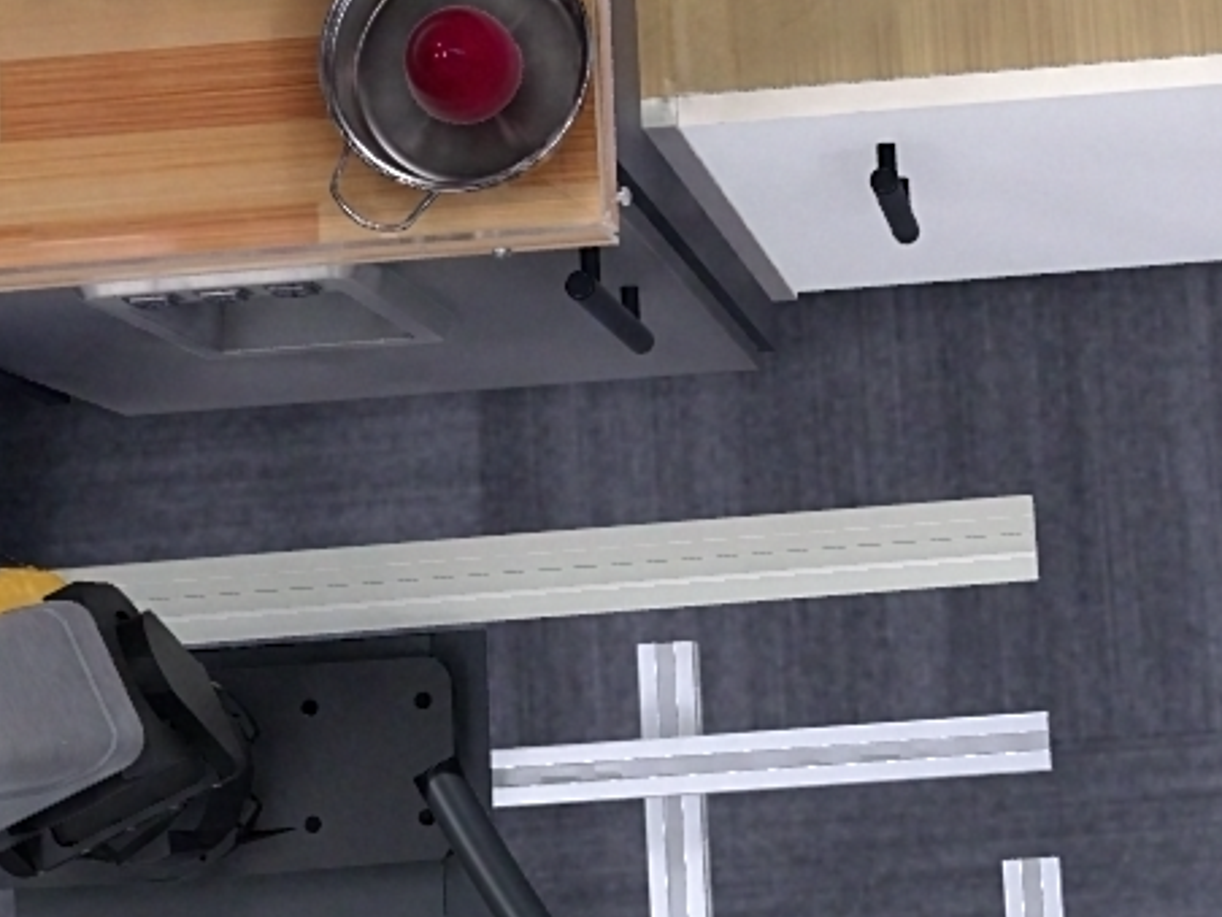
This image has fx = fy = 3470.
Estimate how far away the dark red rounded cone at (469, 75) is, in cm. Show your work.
Actual size ≈ 4.4 cm
Edges: (419, 24), (502, 108)
Apparent size = √((502 − 419)² + (108 − 24)²) = 118 px
Distance from the camera = focal length × actual size / apparent size = 3470 × 4.4 / 118 = 129.4 cm
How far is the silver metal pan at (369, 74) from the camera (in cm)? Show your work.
Actual size ≈ 9.8 cm
Edges: (319, 71), (591, 44)
Apparent size = √((591 − 319)² + (71 − 44)²) = 273 px
Distance from the camera = focal length × actual size / apparent size = 3470 × 9.8 / 273 = 124.6 cm
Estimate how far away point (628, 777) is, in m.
1.218
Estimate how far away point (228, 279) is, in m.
1.376
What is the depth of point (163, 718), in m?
1.105
